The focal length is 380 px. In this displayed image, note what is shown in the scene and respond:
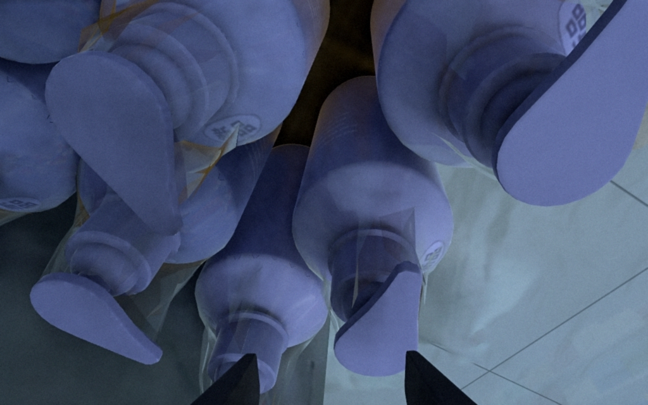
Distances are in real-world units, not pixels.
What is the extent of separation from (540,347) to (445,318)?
0.377 m

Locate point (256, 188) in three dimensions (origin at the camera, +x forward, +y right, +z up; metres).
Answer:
(0.269, -0.048, 0.010)

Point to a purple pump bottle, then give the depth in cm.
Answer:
(385, 232), 14.3 cm

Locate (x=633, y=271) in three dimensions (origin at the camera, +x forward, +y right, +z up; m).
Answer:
(1.156, 0.941, -0.209)

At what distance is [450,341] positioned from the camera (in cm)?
140.4

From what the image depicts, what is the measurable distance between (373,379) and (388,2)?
1.636 metres

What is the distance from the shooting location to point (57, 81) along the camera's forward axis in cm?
8.8

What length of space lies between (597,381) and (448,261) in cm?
87.2

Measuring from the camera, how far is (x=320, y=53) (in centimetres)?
28.7

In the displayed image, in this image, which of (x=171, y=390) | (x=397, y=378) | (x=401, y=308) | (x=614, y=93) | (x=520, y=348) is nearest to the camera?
(x=614, y=93)

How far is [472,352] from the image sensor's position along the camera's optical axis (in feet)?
4.691

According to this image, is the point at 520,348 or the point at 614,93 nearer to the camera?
the point at 614,93

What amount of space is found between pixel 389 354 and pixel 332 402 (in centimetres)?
177.8

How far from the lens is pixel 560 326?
131.4 cm

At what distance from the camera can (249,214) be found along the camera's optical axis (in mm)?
241

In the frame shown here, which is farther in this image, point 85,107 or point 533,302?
point 533,302

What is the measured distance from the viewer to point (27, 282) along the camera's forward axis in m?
0.208

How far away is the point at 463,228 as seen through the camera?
1.121m
